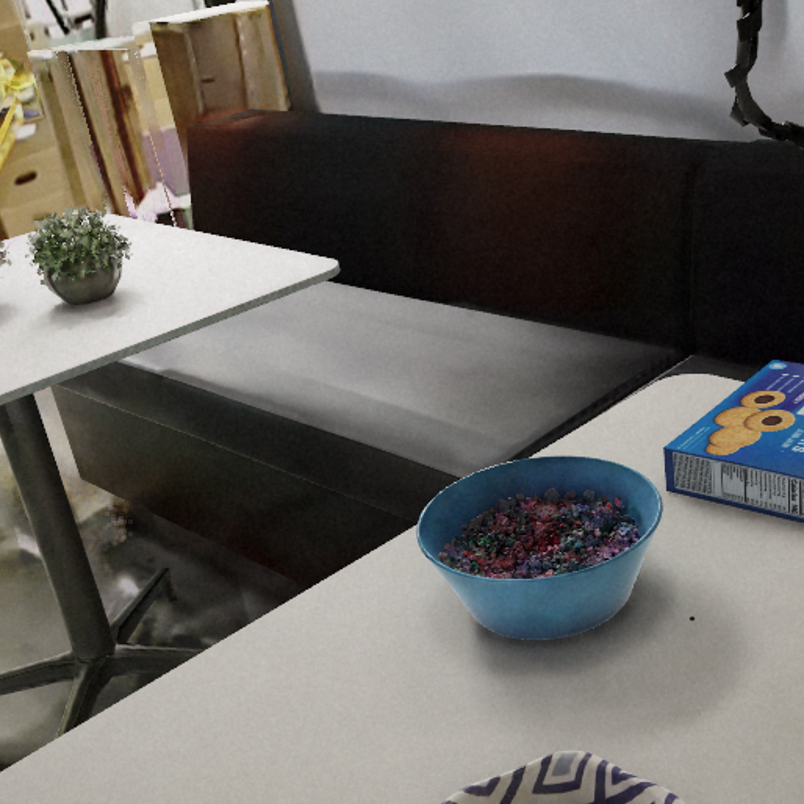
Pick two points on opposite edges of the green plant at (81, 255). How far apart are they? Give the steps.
Actual size ≈ 13.9 cm
Edge pixels: (34, 230), (121, 276)
Size in the image = √((121 - 34)² + (276 - 230)²) = 98 px
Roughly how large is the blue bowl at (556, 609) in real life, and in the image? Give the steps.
Actual size ≈ 16.0 cm
Edge pixels: (421, 547), (649, 547)
Size in the image = 649 - 421 = 228 px
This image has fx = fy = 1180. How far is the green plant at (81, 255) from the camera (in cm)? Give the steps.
Distance = focal length × actual size / size in the image = 1180 × 13.9 / 98 = 167.4 cm
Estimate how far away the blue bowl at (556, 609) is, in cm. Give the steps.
Distance = focal length × actual size / size in the image = 1180 × 16.0 / 228 = 82.8 cm
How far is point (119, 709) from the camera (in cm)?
79.7
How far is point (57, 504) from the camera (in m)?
1.825
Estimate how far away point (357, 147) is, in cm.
231.4
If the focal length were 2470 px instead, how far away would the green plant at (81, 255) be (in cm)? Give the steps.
Distance = focal length × actual size / size in the image = 2470 × 13.9 / 98 = 350.3 cm
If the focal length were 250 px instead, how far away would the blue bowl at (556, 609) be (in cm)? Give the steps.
Distance = focal length × actual size / size in the image = 250 × 16.0 / 228 = 17.5 cm
